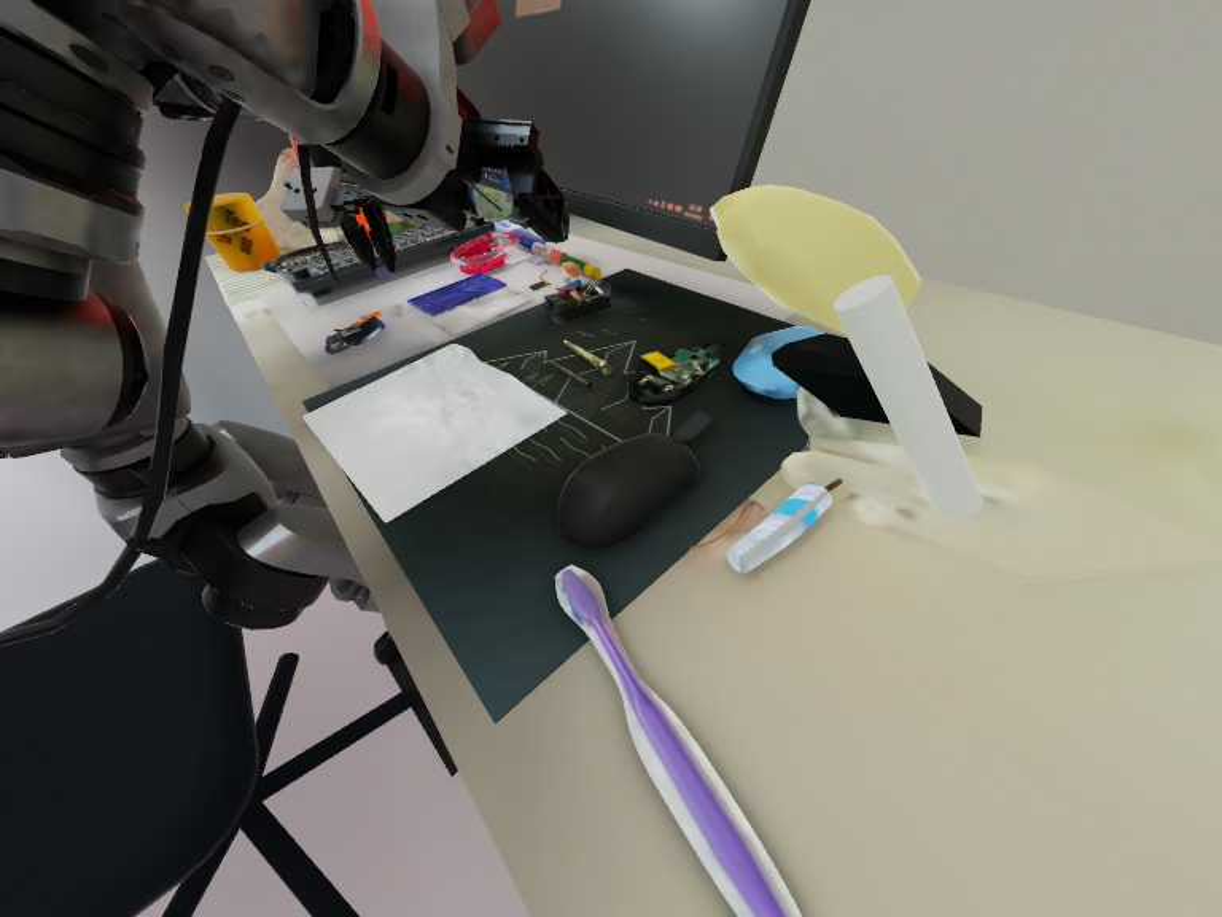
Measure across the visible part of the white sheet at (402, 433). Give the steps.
True size ≈ 18.4 cm
Opposite edges: (343, 470), (505, 372)
Size in pixels = √((505 - 343)² + (470 - 372)²) = 189 px
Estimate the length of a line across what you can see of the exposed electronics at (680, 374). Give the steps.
True size ≈ 9.4 cm
Opposite edges: (627, 382), (714, 370)
Size in pixels = √((714 - 627)² + (382 - 370)²) = 88 px
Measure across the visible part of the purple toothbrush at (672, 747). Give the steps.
True size ≈ 2.6 cm
Opposite edges: (644, 766), (691, 736)
Size in pixels = √((691 - 644)² + (766 - 736)²) = 56 px
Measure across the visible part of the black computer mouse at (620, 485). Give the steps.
True size ≈ 6.1 cm
Opposite edges: (594, 455), (649, 519)
Size in pixels = √((649 - 594)² + (519 - 455)²) = 84 px
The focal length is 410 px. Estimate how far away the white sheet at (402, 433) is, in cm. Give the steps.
Depth = focal length · true size / size in pixels = 410 · 18.4 / 189 = 39.9 cm
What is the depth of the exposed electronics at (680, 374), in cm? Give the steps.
Depth = focal length · true size / size in pixels = 410 · 9.4 / 88 = 43.8 cm
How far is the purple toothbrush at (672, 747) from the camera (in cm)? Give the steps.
Depth = focal length · true size / size in pixels = 410 · 2.6 / 56 = 19.0 cm
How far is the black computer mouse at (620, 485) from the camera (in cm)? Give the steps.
Depth = focal length · true size / size in pixels = 410 · 6.1 / 84 = 29.8 cm
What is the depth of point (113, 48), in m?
0.135
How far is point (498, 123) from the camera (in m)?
0.201
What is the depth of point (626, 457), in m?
0.291
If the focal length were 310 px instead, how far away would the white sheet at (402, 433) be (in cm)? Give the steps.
Depth = focal length · true size / size in pixels = 310 · 18.4 / 189 = 30.2 cm
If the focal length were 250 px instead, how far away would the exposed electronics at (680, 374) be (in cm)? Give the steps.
Depth = focal length · true size / size in pixels = 250 · 9.4 / 88 = 26.7 cm
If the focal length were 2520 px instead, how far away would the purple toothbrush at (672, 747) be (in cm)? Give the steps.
Depth = focal length · true size / size in pixels = 2520 · 2.6 / 56 = 117.0 cm
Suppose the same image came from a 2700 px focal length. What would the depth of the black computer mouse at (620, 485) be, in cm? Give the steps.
Depth = focal length · true size / size in pixels = 2700 · 6.1 / 84 = 196.1 cm
